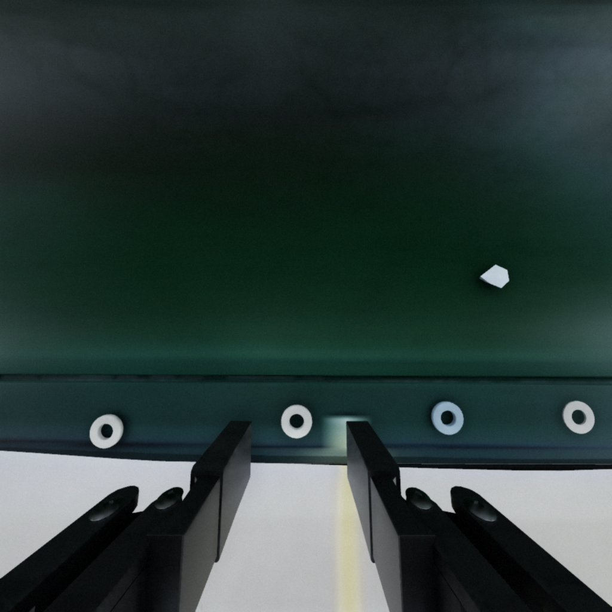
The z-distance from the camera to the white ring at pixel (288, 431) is 3.2in.
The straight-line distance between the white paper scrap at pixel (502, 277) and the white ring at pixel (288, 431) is 5.2in.
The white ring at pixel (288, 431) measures 0.6in across.
